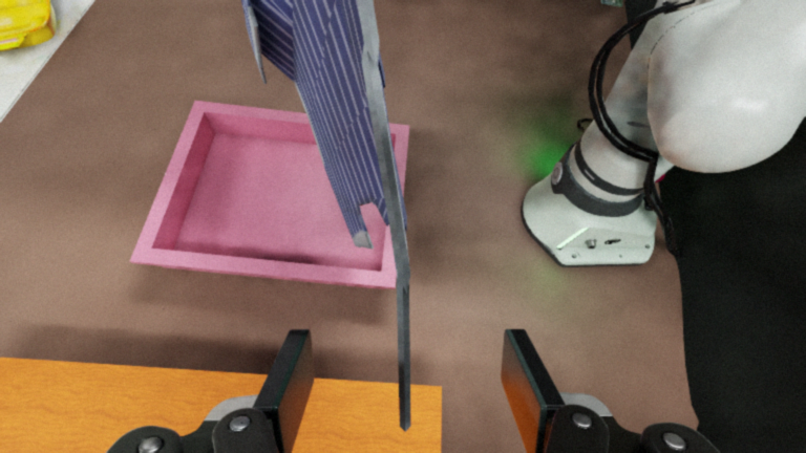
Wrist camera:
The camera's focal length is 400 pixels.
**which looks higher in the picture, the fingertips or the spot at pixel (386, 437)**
In the picture, the fingertips appear higher than the spot at pixel (386, 437).

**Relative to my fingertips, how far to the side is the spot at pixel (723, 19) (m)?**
It comes to 0.260 m right.

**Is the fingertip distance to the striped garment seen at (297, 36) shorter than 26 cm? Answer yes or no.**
No

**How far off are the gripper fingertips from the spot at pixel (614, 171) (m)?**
It's 0.445 m.

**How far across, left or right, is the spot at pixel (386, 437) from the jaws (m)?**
Maybe 0.020 m left.

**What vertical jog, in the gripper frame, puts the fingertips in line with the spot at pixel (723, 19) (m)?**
You'd move 0.144 m up.

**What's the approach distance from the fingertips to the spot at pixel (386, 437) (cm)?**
22.9 cm more.

